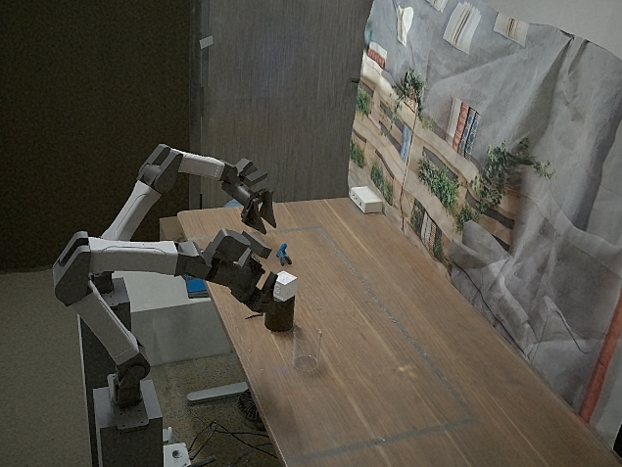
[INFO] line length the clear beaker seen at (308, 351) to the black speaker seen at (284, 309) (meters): 0.2
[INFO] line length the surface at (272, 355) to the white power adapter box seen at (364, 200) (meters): 1.0
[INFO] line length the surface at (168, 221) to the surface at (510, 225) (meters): 2.2
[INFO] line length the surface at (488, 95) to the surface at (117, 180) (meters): 2.3
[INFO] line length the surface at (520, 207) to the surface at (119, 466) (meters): 1.2
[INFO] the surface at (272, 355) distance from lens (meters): 1.9
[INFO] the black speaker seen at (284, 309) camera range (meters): 2.0
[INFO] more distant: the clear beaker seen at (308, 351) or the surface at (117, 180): surface at (117, 180)
